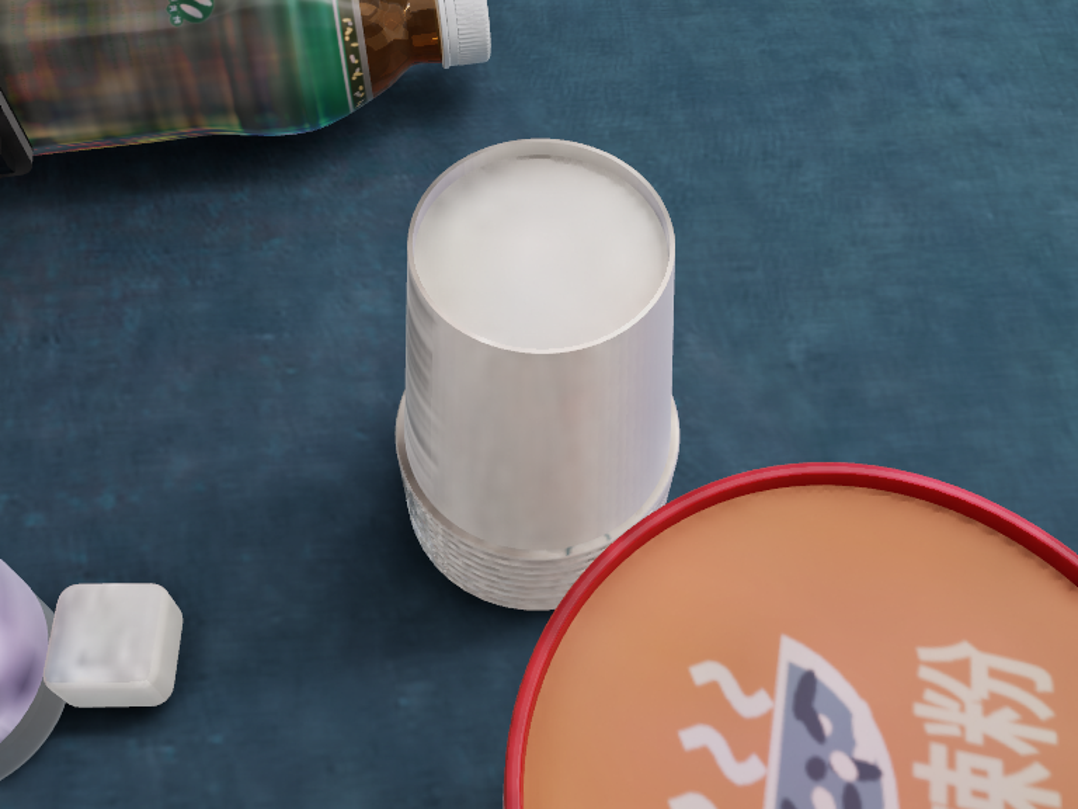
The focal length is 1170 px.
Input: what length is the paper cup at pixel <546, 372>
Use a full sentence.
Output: In the real world, the longest dimension of the paper cup at pixel <546, 372> is about 102 millimeters.
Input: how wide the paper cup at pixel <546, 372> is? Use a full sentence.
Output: A gripper closing on the paper cup at pixel <546, 372> needs an opening of about 57 millimeters.
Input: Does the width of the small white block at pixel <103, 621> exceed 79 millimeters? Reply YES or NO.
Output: NO
